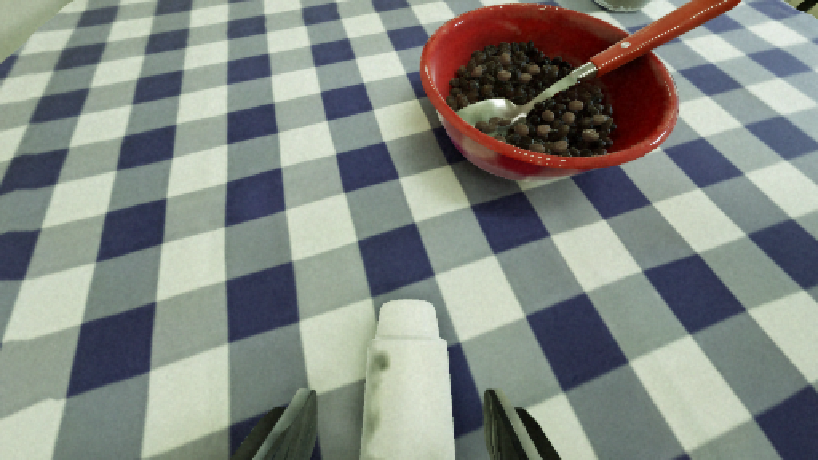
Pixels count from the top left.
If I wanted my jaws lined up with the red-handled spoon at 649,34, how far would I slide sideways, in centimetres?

right: 16.1 cm

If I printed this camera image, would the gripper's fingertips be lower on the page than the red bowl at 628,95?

yep

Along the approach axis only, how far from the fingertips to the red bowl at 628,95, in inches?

3.1 in

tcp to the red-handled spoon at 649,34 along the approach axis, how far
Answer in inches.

2.5 in

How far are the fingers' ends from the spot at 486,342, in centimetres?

6.7 cm

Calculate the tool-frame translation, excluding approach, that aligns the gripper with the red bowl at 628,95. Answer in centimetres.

right: 16.2 cm; up: 16.5 cm

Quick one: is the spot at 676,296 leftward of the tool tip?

nope

